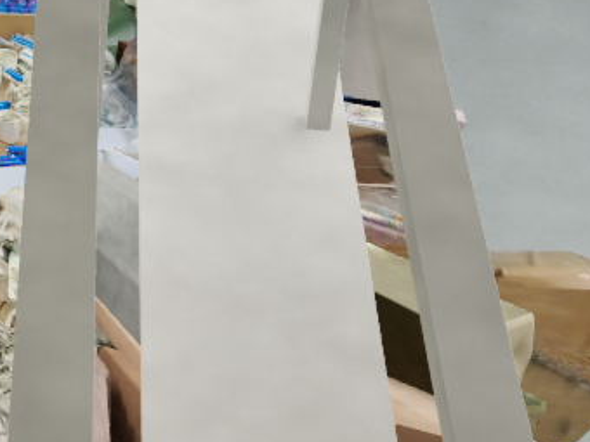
What is the range offset of pixel (250, 21) behind pixel (186, 387)?
Options: 191cm | 89cm
89cm
what is distance of pixel (214, 392) to the camera
Options: 61cm | 178cm | 304cm | 104cm
304cm
Depth ordering question: pixel (157, 115) in front of pixel (231, 363) relative to the camera?
Options: Yes | No
No
I need to know: is pixel (306, 260) over 600cm from the camera?
Options: No | Yes
No
Distance of pixel (238, 415) from the lens?
Options: 145cm | 300cm
300cm
How far from pixel (231, 363) is pixel (214, 392)?
Options: 7cm | 17cm | 11cm | 26cm
7cm
